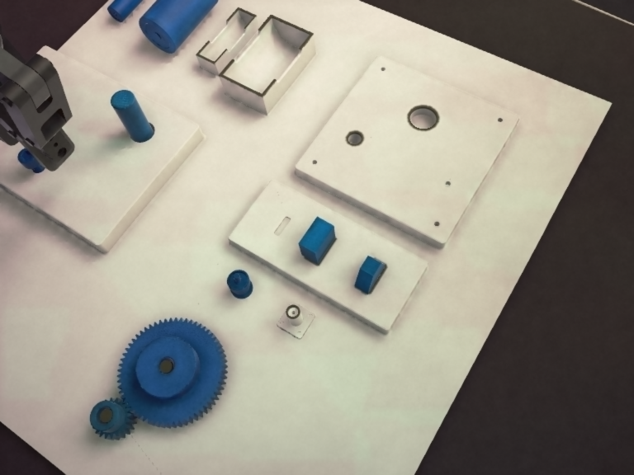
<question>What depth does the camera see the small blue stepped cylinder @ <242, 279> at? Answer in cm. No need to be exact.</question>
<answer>It's about 34 cm away.</answer>
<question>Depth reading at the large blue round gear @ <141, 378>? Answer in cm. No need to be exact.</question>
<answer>31 cm, roughly.</answer>
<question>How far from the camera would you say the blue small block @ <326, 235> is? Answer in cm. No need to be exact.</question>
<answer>Roughly 34 cm from the viewpoint.</answer>
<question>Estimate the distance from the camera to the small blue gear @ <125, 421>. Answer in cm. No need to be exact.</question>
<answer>It's roughly 31 cm from the lens.</answer>
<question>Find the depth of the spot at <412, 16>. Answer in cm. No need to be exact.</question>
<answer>The spot at <412, 16> sits about 45 cm away.</answer>
